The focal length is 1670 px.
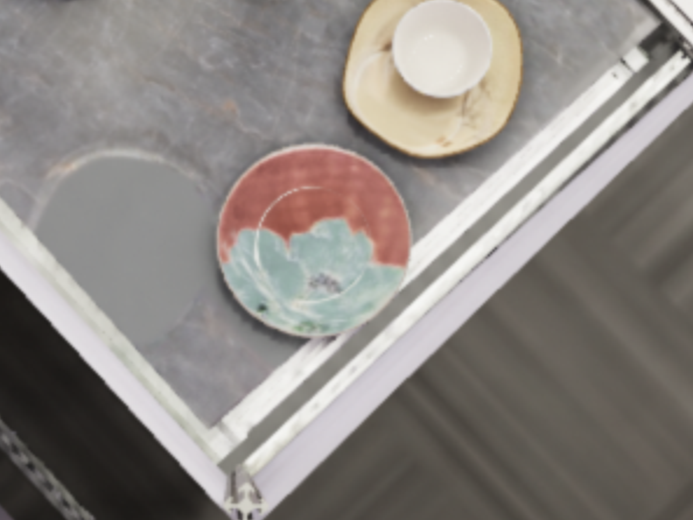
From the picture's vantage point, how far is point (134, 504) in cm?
277.8

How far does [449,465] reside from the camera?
282.1 centimetres

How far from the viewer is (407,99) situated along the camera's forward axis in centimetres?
194.1

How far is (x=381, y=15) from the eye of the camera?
6.364 feet

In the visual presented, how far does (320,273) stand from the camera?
6.260 feet

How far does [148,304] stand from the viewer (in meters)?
1.895

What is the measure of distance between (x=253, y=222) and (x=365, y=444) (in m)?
0.985

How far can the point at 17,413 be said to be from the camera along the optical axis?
2.786 metres

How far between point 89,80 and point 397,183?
37.5 cm

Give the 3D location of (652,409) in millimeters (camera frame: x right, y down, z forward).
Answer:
(520, 255, 2856)

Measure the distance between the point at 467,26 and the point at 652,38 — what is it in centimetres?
22.8

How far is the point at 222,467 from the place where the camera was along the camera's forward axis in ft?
6.385

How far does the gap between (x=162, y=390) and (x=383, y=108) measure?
16.27 inches

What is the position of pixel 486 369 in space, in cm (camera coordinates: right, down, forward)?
(23.8, 18.7, 284.7)

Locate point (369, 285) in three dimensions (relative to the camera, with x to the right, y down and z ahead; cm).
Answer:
(2.6, 2.9, 190.4)

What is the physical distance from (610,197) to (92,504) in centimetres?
103.1

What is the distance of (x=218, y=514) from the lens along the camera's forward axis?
278.5 cm
